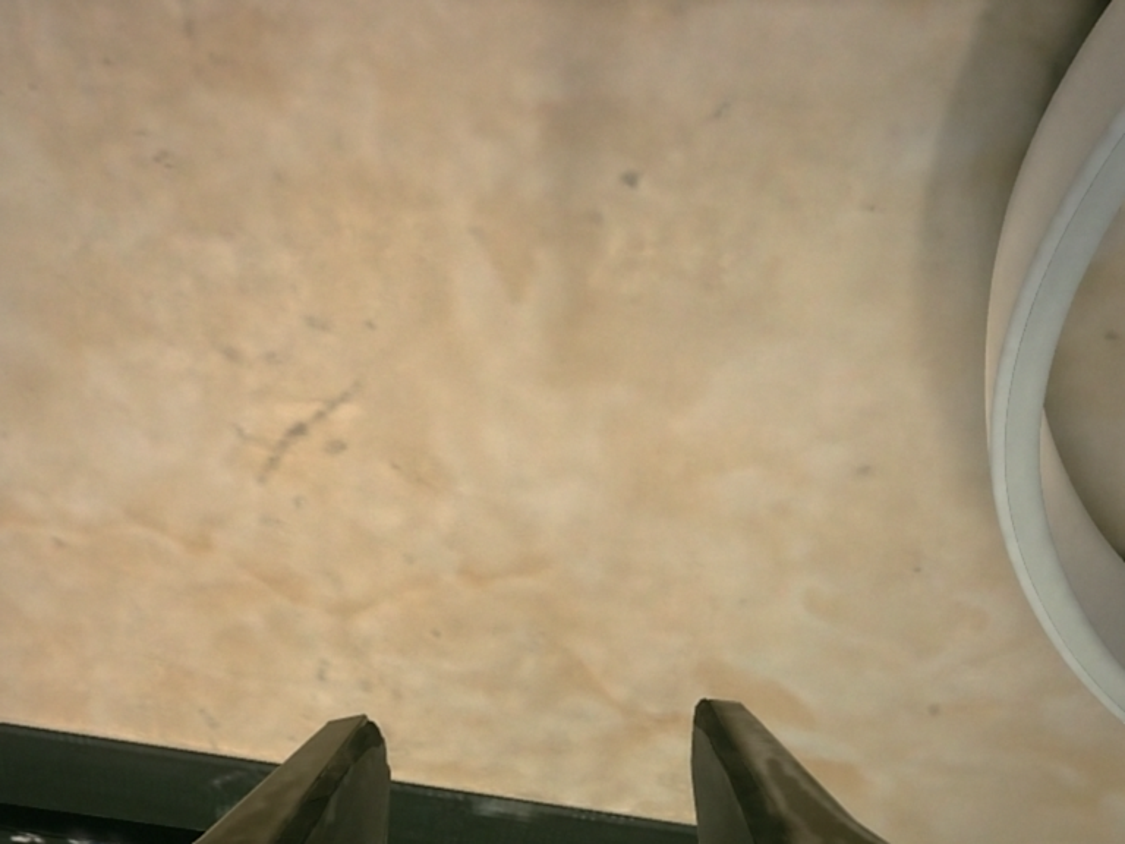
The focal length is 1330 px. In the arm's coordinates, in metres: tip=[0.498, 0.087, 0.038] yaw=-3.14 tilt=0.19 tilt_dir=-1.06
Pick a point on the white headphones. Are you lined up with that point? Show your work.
White headphones: at (1030, 498)
Going straight down, the gripper lands at: (592, 242)
Error right in the picture ≈ 0.071 m
Error up in the picture ≈ -0.026 m
Picture right, in the arm's axes = (cos(yaw), sin(yaw)) = (cos(-3.14), sin(-3.14)) = (-1.000, -0.002)
Picture up, in the arm's axes = (-sin(yaw), cos(yaw)) = (0.002, -1.000)
Move = error right × picture right + error up × picture up = 0.071 × (-1.000, -0.002) + (-0.026) × (0.002, -1.000) = (-0.071, 0.026) m
New position = tip + move = (0.498, 0.087) + (-0.071, 0.026) = (0.427, 0.113) m
Distance to move = √((-0.071)² + 0.026²) = 0.076 m
Lined up (within 0.02 m)? 0.076 ≥ 0.02, so no
